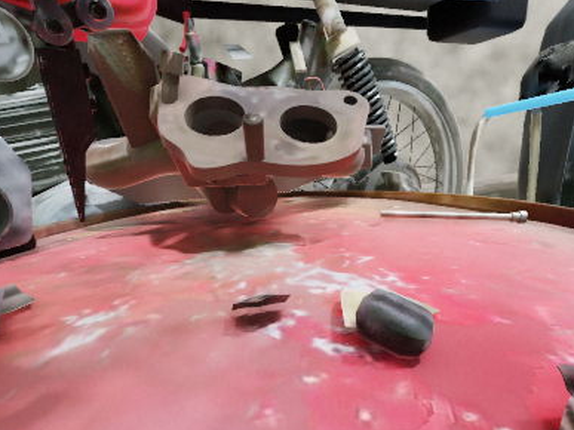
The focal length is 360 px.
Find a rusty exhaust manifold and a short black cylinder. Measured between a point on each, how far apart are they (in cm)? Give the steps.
Rusty exhaust manifold: pixel (284, 141), depth ≈ 22.6 cm
Short black cylinder: pixel (393, 332), depth ≈ 11.8 cm
Difference across the image ≈ 10.5 cm
Depth difference = 22.6 - 11.8 = 10.8 cm
Total distance = sqrt(difference across the image^2 + depth difference^2) = sqrt(10.5^2 + 10.8^2) = 15.1 cm
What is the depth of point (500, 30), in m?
0.79
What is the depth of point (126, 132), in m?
0.30
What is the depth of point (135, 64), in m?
0.25
